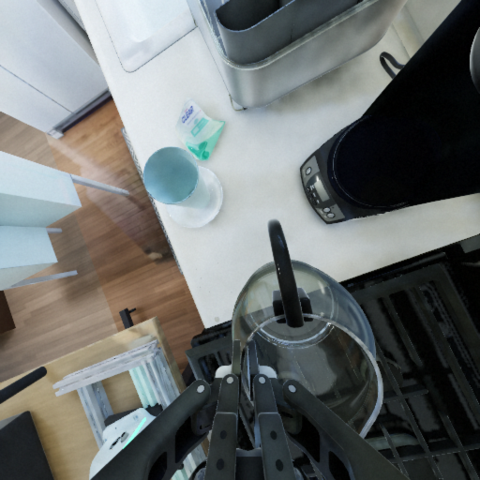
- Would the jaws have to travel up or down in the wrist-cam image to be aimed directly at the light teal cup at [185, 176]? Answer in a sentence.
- That's a move up.
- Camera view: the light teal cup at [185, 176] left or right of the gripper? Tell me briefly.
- Left!
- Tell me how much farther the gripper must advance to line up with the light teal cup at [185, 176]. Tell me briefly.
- The light teal cup at [185, 176]: 17 cm.
